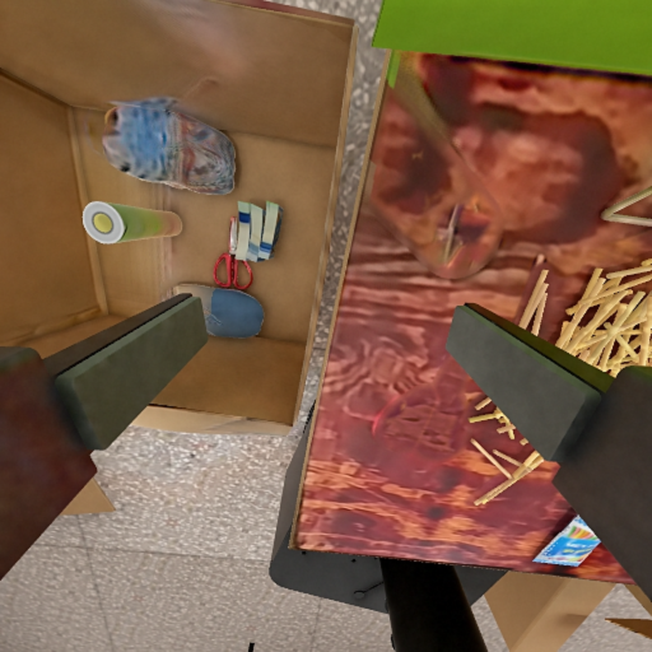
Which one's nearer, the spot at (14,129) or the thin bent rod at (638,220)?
The thin bent rod at (638,220).
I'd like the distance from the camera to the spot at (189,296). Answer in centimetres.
~8.4 centimetres.
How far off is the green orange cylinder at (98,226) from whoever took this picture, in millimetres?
~372 millimetres.
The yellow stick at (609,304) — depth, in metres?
~0.202 metres.
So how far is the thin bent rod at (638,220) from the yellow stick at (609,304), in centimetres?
~6.4 centimetres.
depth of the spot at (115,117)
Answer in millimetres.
~423 millimetres.
